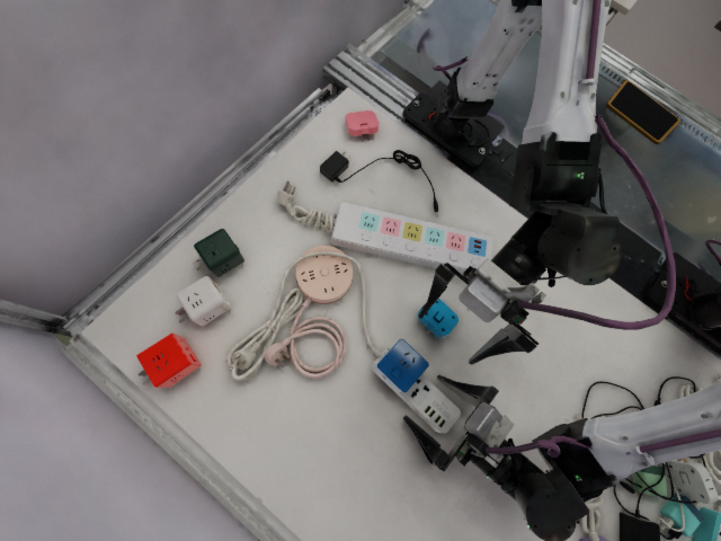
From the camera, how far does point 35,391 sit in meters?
0.494

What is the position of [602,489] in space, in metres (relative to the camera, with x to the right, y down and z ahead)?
(0.321, 0.291, 0.502)

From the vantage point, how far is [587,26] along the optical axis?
1.242ft

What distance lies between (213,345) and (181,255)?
17.7 centimetres

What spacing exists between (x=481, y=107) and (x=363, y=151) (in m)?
0.244

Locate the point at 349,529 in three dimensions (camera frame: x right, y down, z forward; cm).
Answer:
(-1.7, 39.9, 58.3)

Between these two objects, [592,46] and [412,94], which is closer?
[592,46]

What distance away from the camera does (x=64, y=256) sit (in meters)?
0.604

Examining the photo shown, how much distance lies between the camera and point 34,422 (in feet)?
1.444

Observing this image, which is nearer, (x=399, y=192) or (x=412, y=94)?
(x=399, y=192)

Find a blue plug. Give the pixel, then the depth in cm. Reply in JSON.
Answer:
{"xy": [403, 358], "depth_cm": 57.7}

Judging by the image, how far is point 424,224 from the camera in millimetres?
716

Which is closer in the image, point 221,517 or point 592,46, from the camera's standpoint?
point 592,46

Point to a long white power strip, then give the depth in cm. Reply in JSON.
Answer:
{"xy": [348, 224], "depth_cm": 70.2}

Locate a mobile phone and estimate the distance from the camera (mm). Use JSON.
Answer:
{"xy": [646, 116], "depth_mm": 878}

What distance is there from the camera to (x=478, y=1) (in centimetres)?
95.1

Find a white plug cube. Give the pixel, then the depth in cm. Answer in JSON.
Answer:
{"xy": [212, 302], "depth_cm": 60.9}

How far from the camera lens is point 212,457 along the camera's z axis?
617 mm

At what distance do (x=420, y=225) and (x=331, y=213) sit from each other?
17.4cm

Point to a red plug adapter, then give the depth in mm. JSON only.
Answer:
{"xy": [175, 357], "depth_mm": 577}

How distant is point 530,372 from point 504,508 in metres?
0.226

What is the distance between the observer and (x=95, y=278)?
697 mm
